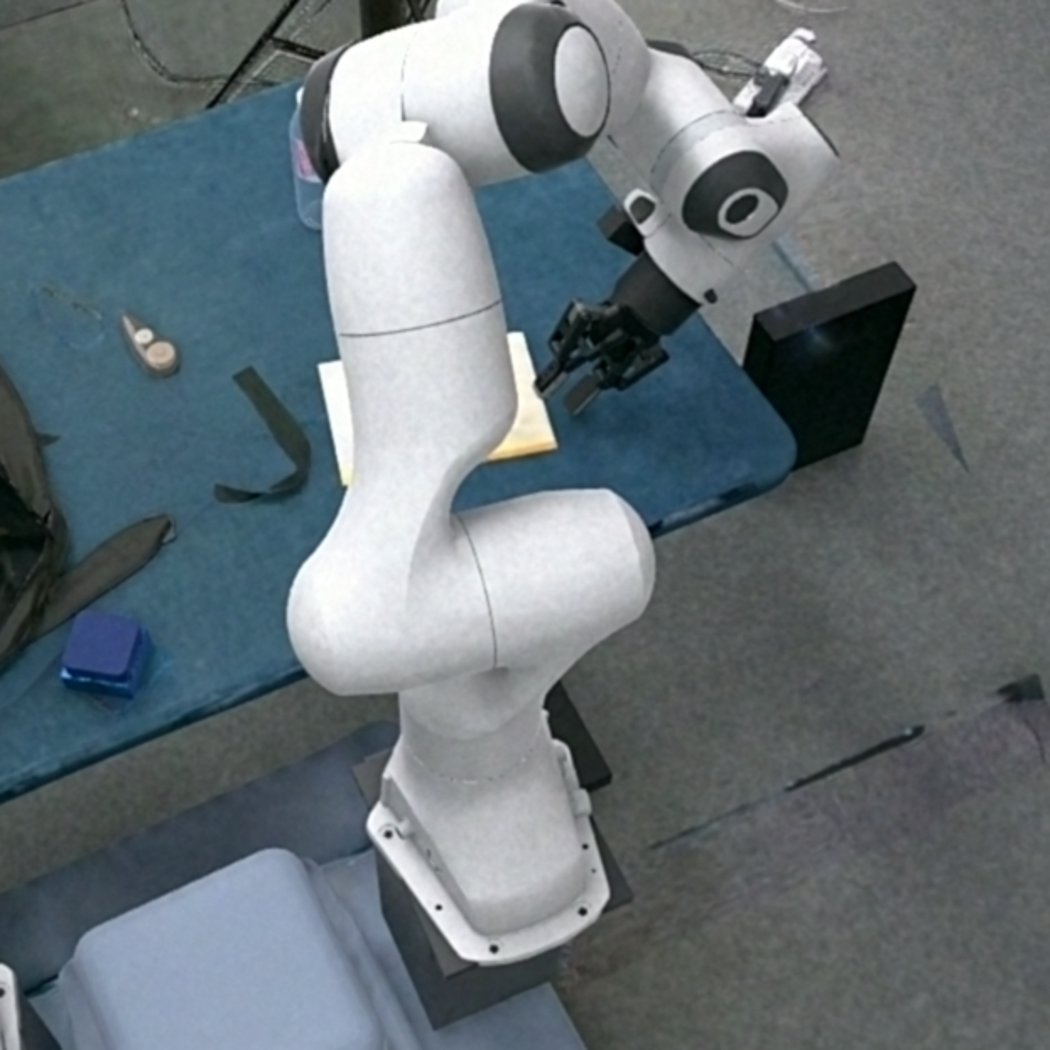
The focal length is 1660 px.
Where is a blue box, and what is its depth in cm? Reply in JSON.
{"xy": [92, 645], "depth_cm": 147.4}
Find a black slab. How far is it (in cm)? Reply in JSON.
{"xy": [822, 365], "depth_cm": 232.4}
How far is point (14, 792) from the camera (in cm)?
146.1
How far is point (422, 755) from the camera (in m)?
1.276
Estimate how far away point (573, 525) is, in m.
1.107
